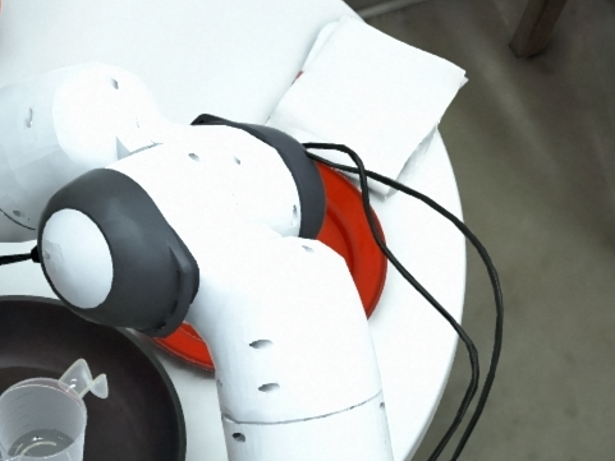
how much farther the point at x=518, y=10 is than the point at x=97, y=353 (centimetres): 121
camera range to the clear plastic measuring cup located at x=59, y=453 (centimetres): 238
measured depth of the point at x=443, y=74 (centimetres): 271
depth of the point at x=389, y=302 (centimetres): 259
straight-line distance the clear plastic measuring cup located at x=59, y=453 to the point at x=518, y=10 (centimetres): 152
range to the point at x=132, y=395 (centimetres): 250
